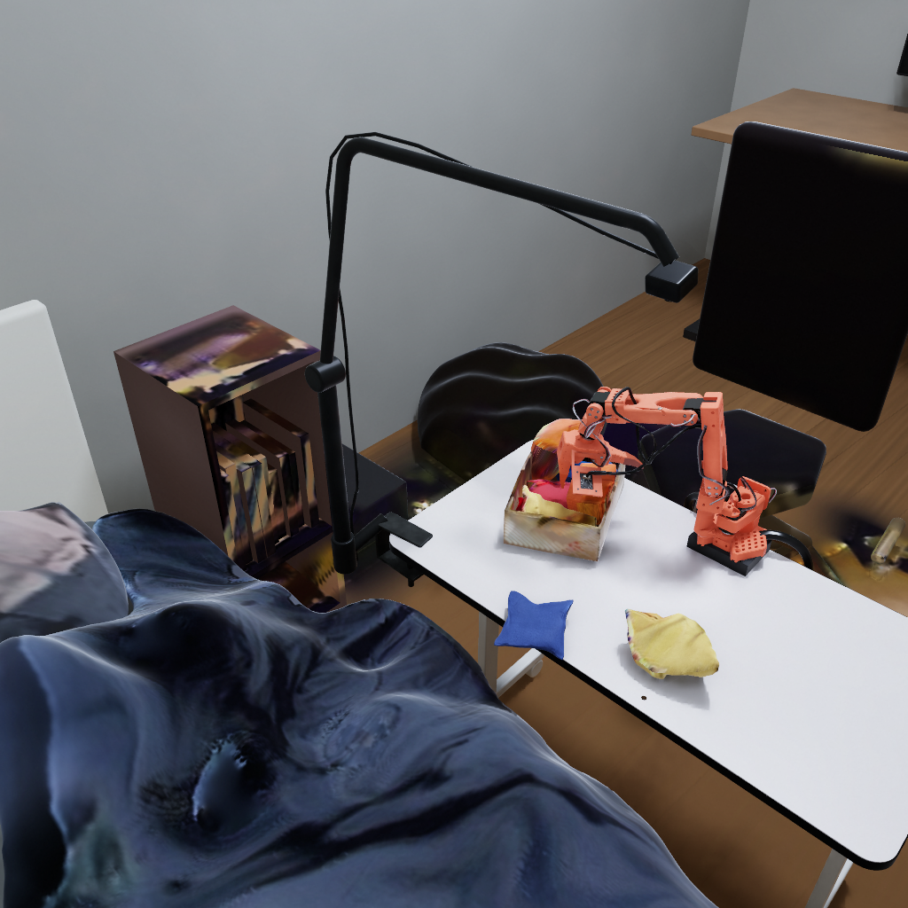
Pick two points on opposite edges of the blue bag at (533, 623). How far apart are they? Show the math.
True span ≈ 8.4 cm
Edges: (506, 618), (565, 629)
Span in the image = √((565 − 506)² + (629 − 618)²) = 60 px
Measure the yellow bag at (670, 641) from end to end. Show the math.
True span ≈ 10.4 cm
Edges: (628, 644), (710, 640)
Span in the image = √((710 − 628)² + (644 − 640)²) = 82 px
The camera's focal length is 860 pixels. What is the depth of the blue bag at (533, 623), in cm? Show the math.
Distance from the camera = focal length × true span / span in the image = 860 × 8.4 / 60 = 120.4 cm
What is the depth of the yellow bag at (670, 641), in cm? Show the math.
Distance from the camera = focal length × true span / span in the image = 860 × 10.4 / 82 = 109.1 cm
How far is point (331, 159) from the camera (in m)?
1.097
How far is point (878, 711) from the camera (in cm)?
109.6
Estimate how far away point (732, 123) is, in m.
2.743
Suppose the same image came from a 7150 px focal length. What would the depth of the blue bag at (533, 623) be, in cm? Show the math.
Distance from the camera = focal length × true span / span in the image = 7150 × 8.4 / 60 = 1001.0 cm
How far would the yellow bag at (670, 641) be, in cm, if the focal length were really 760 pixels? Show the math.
Distance from the camera = focal length × true span / span in the image = 760 × 10.4 / 82 = 96.4 cm
